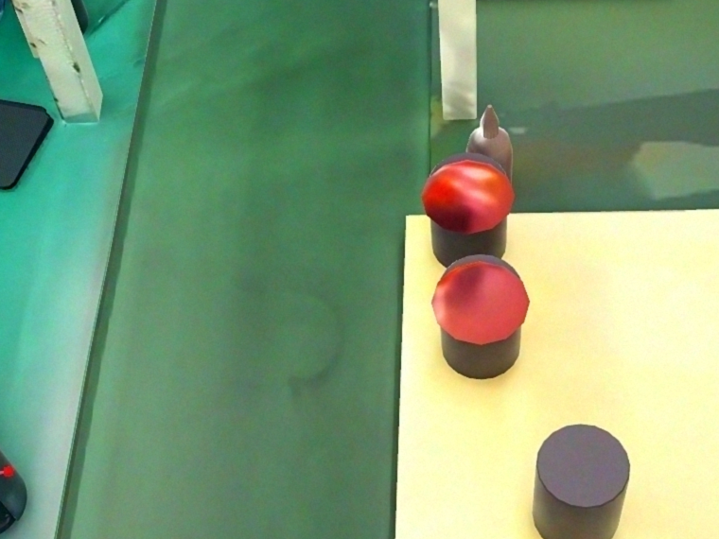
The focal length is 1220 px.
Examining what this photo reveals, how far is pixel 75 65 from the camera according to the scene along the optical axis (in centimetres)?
127.7

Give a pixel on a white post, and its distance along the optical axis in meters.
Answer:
(57, 55), 1.264 meters

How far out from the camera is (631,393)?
109.3 cm

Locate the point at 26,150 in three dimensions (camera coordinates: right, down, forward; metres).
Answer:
(-0.360, -0.129, 1.327)

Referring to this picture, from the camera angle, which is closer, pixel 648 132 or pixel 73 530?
pixel 73 530

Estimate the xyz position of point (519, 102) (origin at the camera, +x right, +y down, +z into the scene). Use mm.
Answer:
(173, -180, 1318)

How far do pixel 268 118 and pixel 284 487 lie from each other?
447 millimetres

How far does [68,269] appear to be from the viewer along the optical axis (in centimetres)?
124.3

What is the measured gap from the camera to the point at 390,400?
1150 millimetres

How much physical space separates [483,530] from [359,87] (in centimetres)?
55.8

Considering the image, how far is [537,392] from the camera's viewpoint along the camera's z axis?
1.101 meters

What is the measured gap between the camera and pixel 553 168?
4.145ft

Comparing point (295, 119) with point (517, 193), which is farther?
point (295, 119)

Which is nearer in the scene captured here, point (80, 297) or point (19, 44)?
point (80, 297)

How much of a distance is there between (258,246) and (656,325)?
0.411 m

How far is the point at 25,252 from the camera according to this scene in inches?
49.62

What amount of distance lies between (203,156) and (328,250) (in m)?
0.193

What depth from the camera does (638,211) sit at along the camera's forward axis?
1.205 m
